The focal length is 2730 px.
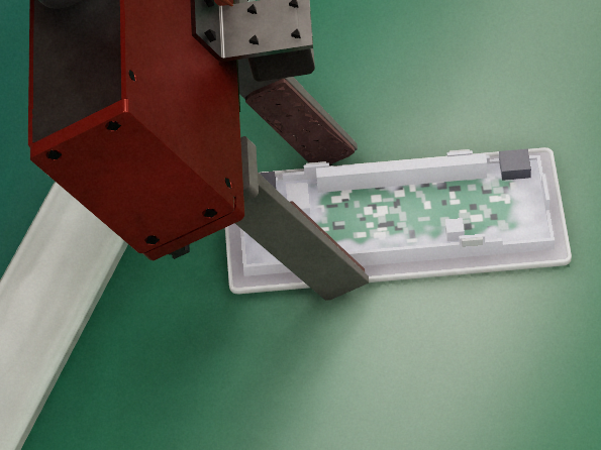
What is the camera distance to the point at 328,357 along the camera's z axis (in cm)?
108.2

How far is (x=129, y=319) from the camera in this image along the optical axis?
1.10m

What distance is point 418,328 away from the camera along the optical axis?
3.572 ft

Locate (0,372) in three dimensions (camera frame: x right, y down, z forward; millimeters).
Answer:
(-118, 58, 1077)

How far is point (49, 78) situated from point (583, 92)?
284 millimetres

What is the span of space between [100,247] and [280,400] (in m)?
0.10

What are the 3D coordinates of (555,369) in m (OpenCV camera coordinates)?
(0.100, 0.057, 1.073)

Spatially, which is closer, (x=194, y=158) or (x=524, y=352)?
(x=194, y=158)

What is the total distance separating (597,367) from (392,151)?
0.458 feet

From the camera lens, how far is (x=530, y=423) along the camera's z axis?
3.468 feet

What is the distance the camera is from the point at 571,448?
104.9 cm

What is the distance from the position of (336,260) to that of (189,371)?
0.07 m

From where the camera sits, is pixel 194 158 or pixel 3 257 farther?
pixel 3 257

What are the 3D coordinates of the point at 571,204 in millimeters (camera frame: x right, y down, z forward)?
(112, -9, 1126)

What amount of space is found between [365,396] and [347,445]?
0.02 metres

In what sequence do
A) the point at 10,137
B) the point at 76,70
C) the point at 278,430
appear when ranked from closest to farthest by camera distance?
the point at 76,70, the point at 278,430, the point at 10,137

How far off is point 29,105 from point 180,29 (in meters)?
0.07

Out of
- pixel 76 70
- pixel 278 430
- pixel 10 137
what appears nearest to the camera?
pixel 76 70

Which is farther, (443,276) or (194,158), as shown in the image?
(443,276)

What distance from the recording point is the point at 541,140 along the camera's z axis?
3.769 ft

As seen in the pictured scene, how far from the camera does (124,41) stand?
961 mm

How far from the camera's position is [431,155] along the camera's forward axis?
1.15m

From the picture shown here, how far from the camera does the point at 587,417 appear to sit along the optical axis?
1058 mm
